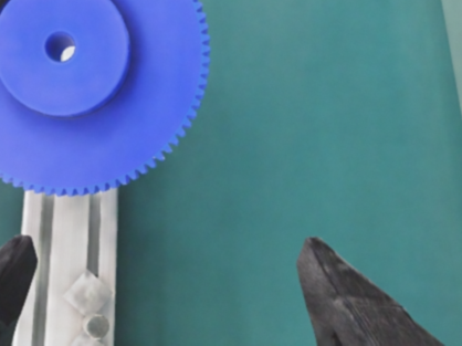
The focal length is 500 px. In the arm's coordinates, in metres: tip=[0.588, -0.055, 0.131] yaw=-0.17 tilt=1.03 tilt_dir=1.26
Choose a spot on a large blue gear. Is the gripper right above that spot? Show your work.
Large blue gear: pixel (12, 103)
Where the gripper would land: (105, 280)
Error right in the image: about -0.052 m
Error up in the image: about 0.067 m
Image right, in the arm's axes = (cos(yaw), sin(yaw)) = (cos(-0.17), sin(-0.17)) = (0.986, -0.169)
Image up, in the arm's axes = (-sin(yaw), cos(yaw)) = (0.169, 0.986)
Move = error right * image right + error up * image up = -0.052 * (0.986, -0.169) + 0.067 * (0.169, 0.986) = (-0.040, 0.075) m
Target = tip + move = (0.588, -0.055) + (-0.040, 0.075) = (0.548, 0.020) m
Distance to move = sqrt((-0.040)^2 + 0.075^2) = 0.085 m
Lined up (within 0.02 m)? 0.085 >= 0.02, so no
